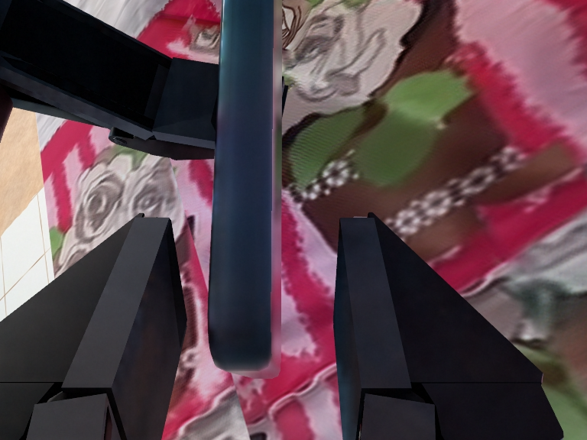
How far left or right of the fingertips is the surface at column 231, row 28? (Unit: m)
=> left: 0.003 m
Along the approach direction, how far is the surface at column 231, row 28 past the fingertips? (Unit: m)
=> about 0.009 m
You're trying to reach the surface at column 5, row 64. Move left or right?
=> left
